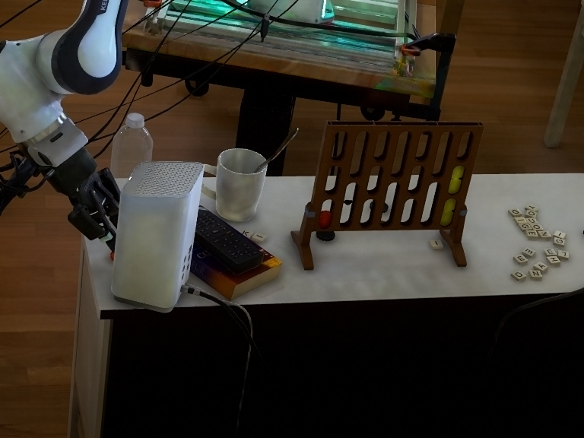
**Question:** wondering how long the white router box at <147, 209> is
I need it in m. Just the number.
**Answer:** 0.22

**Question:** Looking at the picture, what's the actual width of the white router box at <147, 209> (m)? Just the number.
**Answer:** 0.12

